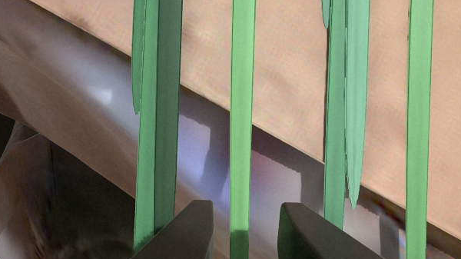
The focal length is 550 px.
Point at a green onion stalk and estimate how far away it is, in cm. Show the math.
Position in the image: (156, 154)
Edge pixels: (132, 89), (179, 91)
Apparent size = sqrt((179 - 132)**2 + (91 - 89)**2) = 47 px
Physical size ~ 1.1 cm
Depth = focal length * physical size / apparent size = 550 * 1.1 / 47 = 12.9 cm
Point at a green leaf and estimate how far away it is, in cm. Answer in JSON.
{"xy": [241, 133], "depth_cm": 12.9}
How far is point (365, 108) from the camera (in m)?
0.128
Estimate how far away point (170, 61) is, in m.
0.127
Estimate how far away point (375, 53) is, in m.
0.131
